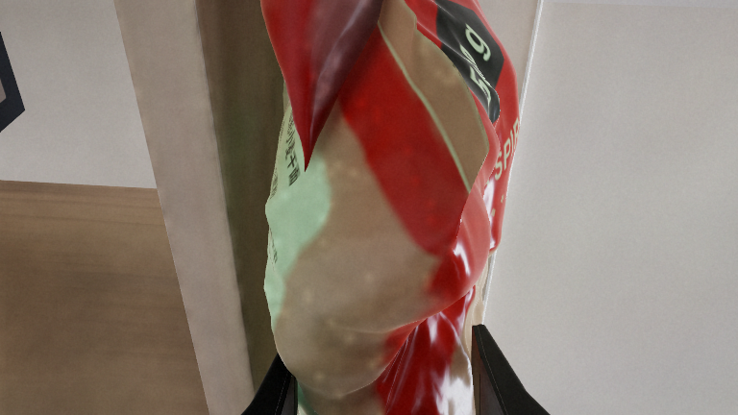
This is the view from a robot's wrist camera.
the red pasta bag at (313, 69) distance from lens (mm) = 108
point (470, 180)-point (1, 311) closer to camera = point (470, 180)
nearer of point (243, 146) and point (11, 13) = point (243, 146)
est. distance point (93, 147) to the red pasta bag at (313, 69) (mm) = 487
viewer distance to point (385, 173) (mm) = 100
